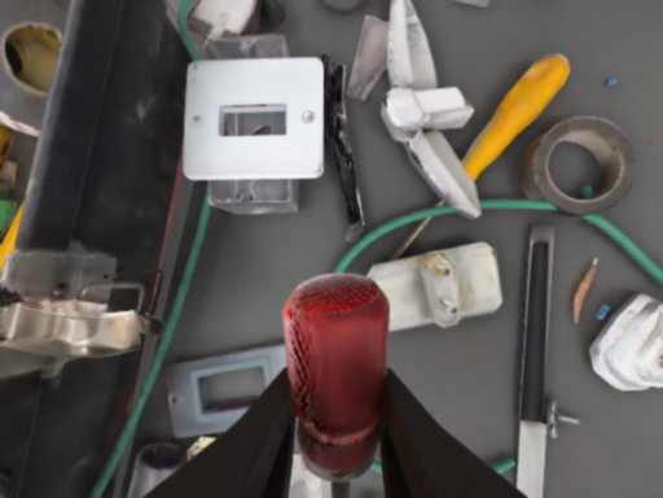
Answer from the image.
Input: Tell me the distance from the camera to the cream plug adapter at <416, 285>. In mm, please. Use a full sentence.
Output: The cream plug adapter at <416, 285> is at a depth of 215mm.
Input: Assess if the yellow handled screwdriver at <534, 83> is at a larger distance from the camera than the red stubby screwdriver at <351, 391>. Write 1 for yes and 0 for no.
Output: 1
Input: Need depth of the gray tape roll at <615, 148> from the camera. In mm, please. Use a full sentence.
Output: The gray tape roll at <615, 148> appears at a camera distance of 213mm.
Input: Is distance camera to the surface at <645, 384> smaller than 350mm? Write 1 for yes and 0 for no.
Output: 1
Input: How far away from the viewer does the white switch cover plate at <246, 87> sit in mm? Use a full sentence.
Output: The depth of the white switch cover plate at <246, 87> is 200mm.
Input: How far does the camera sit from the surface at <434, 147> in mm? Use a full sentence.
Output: The surface at <434, 147> sits 223mm from the camera.
